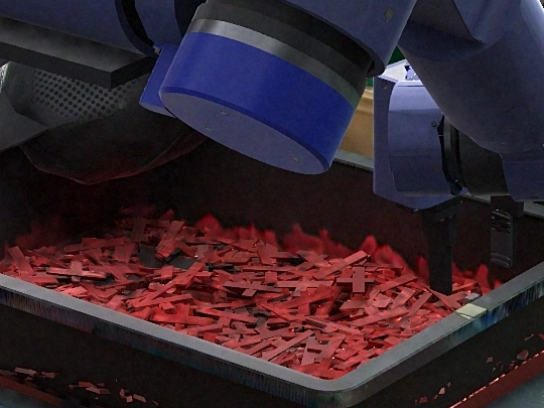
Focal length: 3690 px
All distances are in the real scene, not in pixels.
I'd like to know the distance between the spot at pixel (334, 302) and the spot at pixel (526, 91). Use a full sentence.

The spot at pixel (526, 91) lies at a distance from the spot at pixel (334, 302) of about 0.65 m.

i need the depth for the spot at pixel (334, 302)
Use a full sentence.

The estimated depth of the spot at pixel (334, 302) from the camera is 2.52 m.

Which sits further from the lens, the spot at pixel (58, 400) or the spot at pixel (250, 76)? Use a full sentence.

In this photo, of the spot at pixel (250, 76) and the spot at pixel (58, 400), the more distant one is the spot at pixel (58, 400).

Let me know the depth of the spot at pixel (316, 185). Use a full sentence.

The camera is separated from the spot at pixel (316, 185) by 2.59 m.

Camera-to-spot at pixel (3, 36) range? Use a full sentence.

The spot at pixel (3, 36) is at a depth of 1.75 m.

